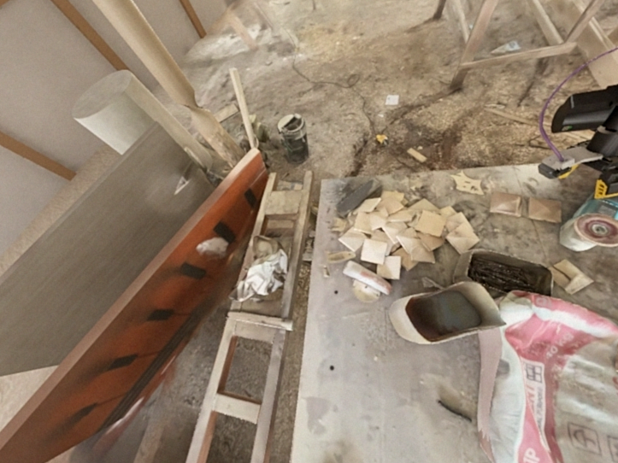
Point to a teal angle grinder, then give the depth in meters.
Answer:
[601,216], 0.504 meters

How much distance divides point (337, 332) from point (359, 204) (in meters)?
0.436

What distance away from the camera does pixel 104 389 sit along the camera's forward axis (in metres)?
0.941

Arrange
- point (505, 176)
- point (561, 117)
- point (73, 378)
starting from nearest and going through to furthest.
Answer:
point (561, 117) < point (505, 176) < point (73, 378)

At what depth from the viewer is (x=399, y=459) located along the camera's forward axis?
46.5cm

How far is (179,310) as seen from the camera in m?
1.114

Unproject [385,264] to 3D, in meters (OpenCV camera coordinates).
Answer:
(0.234, 0.102, 0.641)

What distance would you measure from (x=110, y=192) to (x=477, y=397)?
1.824 meters

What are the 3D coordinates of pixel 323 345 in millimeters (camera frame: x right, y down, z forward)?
(42, 337, 602)

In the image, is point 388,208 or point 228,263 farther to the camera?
point 228,263

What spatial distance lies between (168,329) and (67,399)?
404 millimetres

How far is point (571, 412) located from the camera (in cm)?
43.7

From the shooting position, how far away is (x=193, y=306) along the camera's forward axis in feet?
4.009

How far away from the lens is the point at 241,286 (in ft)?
2.584

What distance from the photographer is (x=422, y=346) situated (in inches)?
21.54

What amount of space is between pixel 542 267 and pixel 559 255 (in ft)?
0.383

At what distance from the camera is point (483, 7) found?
1.506 m

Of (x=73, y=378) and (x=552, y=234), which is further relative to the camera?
(x=73, y=378)
